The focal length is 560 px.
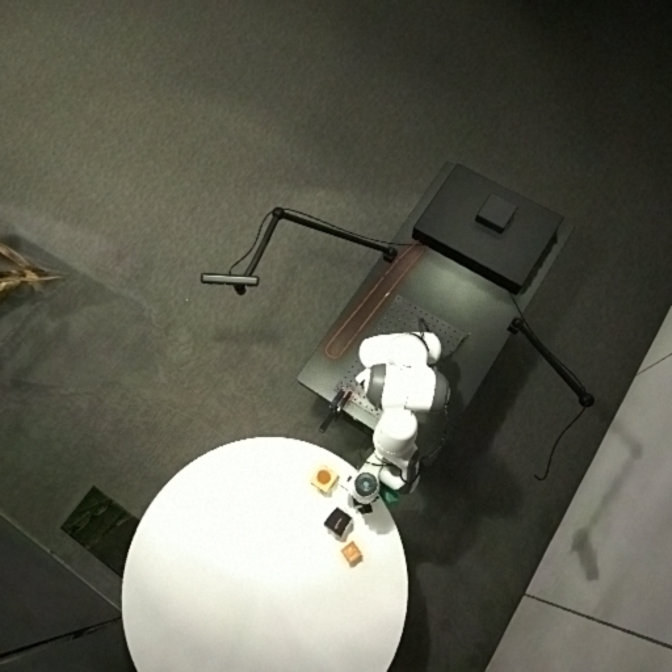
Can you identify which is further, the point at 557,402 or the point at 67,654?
the point at 557,402

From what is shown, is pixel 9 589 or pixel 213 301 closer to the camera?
pixel 9 589

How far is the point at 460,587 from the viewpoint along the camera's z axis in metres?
2.570

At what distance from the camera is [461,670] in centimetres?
246.3

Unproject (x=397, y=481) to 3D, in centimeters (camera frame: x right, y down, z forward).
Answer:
(18.3, 43.6, 168.3)

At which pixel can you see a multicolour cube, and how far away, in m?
[320,477], 1.975 m

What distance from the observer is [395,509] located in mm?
2698

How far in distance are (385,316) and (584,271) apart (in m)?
1.456

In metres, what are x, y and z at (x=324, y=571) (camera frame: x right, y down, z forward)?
(-0.039, 0.817, 1.944)

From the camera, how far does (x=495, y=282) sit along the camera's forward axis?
220.0 centimetres

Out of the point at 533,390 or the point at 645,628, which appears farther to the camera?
the point at 533,390

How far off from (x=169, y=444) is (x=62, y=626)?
949mm

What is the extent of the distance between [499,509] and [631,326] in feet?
3.894

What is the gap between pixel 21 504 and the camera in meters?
2.829

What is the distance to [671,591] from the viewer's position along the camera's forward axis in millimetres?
1446

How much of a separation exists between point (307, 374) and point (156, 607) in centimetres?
96.0

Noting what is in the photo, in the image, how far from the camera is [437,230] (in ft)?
7.220

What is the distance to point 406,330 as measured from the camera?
7.084 ft
